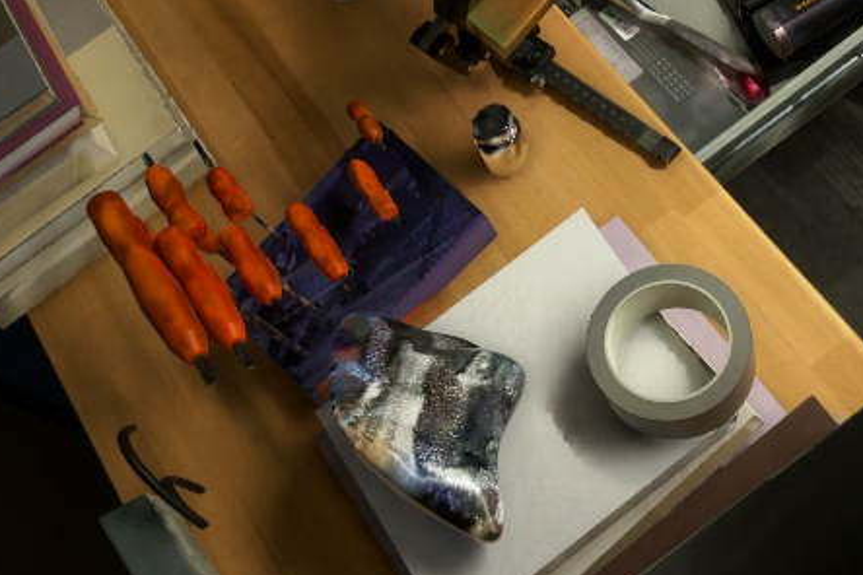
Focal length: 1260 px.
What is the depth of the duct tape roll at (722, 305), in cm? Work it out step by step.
Actual size ≈ 11.3 cm
Edge pixels: (633, 272), (712, 431)
Apparent size = √((712 - 633)² + (431 - 272)²) = 178 px
Depth = focal length · actual size / apparent size = 1260 · 11.3 / 178 = 80.0 cm
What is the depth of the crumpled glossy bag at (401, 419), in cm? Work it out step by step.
Actual size ≈ 11.0 cm
Edge pixels: (330, 399), (499, 447)
Apparent size = √((499 - 330)² + (447 - 399)²) = 176 px
Depth = focal length · actual size / apparent size = 1260 · 11.0 / 176 = 78.8 cm
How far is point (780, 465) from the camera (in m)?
0.785
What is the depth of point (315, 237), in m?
0.833
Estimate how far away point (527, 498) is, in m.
0.814
